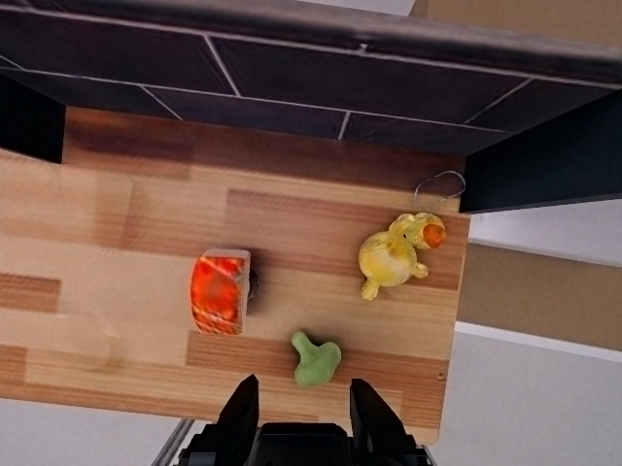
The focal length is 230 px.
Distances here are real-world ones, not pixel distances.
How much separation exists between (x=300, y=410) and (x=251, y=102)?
0.24 m

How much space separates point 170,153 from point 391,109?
0.17 metres

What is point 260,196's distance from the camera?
18.9 centimetres

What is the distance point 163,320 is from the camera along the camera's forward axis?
192 mm

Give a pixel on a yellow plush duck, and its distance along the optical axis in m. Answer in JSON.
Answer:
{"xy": [391, 251], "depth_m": 0.153}

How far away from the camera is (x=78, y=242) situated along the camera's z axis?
18.9cm

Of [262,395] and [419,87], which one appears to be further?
[262,395]

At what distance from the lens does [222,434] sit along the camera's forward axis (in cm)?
9.1

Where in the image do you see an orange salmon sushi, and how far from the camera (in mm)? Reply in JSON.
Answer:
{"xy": [222, 270], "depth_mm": 141}

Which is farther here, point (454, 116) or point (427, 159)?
point (427, 159)

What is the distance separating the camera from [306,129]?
17.4 centimetres

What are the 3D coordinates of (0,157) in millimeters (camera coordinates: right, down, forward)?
(-251, -61, 186)

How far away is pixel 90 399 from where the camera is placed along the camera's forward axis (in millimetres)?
194

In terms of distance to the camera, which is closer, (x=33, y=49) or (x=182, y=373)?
(x=33, y=49)

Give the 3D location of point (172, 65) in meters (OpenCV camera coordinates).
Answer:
(-0.070, -0.084, 0.116)

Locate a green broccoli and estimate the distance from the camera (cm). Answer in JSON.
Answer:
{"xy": [317, 357], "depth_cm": 17.5}

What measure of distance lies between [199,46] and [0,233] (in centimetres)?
23.8

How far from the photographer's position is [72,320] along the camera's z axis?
0.19m

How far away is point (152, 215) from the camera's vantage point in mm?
189

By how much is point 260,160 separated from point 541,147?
0.18 m
